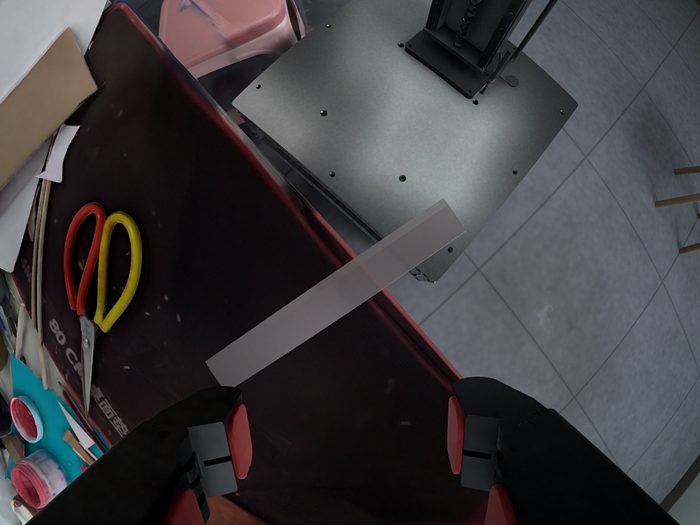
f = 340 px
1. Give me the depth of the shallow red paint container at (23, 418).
243 mm.
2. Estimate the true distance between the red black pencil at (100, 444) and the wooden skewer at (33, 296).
166 mm.
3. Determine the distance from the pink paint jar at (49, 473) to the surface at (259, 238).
374 mm.
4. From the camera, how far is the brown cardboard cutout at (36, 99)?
223 mm.
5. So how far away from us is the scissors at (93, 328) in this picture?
234 mm.
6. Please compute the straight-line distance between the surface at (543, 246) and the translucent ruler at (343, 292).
963 mm.
